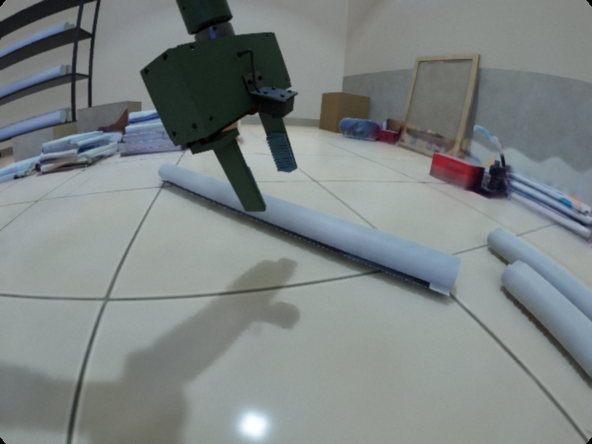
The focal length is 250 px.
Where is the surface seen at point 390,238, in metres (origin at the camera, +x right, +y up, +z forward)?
(0.122, -0.021, 0.309)

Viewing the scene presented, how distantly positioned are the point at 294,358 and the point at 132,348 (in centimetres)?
14.5

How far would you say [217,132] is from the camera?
0.192 m

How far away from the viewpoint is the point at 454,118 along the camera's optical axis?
1.331m

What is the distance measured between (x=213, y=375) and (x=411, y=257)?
0.247 meters

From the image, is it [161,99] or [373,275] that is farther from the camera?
[373,275]

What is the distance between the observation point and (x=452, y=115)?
52.86 inches

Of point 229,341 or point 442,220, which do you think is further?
point 442,220

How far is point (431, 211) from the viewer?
1.785 feet

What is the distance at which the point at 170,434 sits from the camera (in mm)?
113

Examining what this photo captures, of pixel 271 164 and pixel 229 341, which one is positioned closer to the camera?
pixel 229 341

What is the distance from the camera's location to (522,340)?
0.185 metres

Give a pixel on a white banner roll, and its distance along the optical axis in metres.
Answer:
(519, 285), 0.237 metres

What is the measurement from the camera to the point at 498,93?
40.74 inches

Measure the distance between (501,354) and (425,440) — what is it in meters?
0.137

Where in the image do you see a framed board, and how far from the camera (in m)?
(451, 92), 1.326 m

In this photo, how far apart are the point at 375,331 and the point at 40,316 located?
1.200ft

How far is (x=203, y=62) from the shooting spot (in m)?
0.149

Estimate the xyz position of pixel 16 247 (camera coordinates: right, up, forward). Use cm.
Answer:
(-50.5, -4.6, 24.9)

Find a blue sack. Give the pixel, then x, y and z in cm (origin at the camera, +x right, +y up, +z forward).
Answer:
(362, 131), at (54.4, 74.1, 193.4)
